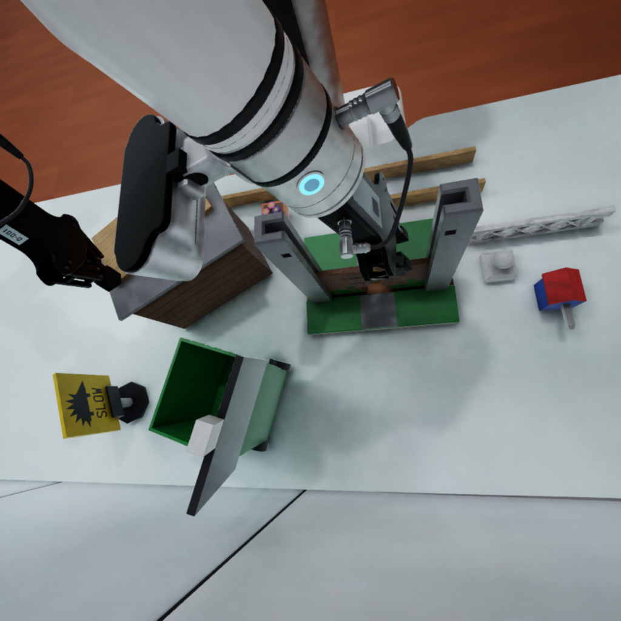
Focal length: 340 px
[request] depth of the trellis at (x=495, y=232)
Give it in millimeters.
[reply] 409 mm
[request] How much is the distance from the sign stand at (x=127, y=398) to the trellis at (x=495, y=232)? Give it in millimeters.
[reply] 548 mm
[request] Depth of the spot at pixel (x=5, y=537) from the viewer? Give it in millimeters.
[reply] 294 mm
[request] What's the z-distance of the sign stand at (x=127, y=398) from the camera? Give it in millimeters.
[reply] 495 mm
